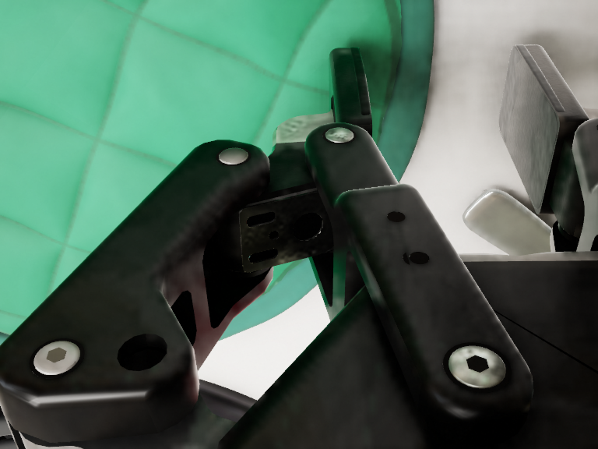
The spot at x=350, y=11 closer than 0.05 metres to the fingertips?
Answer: yes
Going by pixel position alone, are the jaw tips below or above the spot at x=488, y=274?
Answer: above
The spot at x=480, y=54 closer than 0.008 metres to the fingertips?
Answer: no
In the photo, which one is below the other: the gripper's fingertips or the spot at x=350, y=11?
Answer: the gripper's fingertips
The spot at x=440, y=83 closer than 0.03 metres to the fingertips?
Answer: yes
